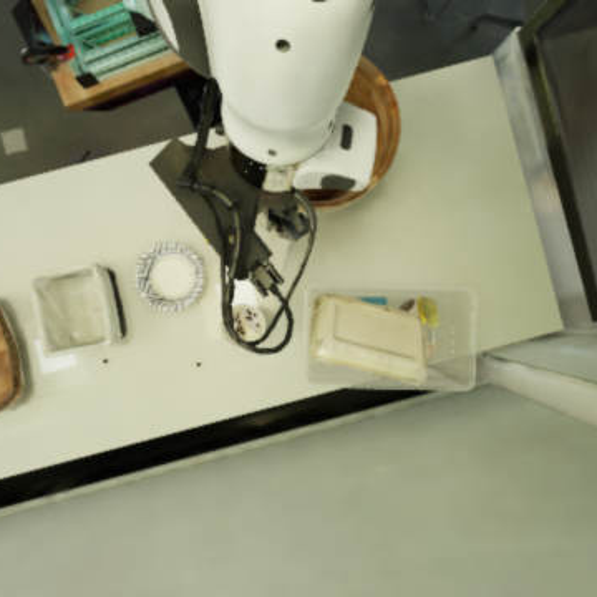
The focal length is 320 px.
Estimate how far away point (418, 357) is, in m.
0.60
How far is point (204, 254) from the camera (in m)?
0.74
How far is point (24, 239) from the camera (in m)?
0.74
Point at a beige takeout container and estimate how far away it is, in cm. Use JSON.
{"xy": [383, 354], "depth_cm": 59.8}
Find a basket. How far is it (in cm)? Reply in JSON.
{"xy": [62, 324], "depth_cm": 71.1}
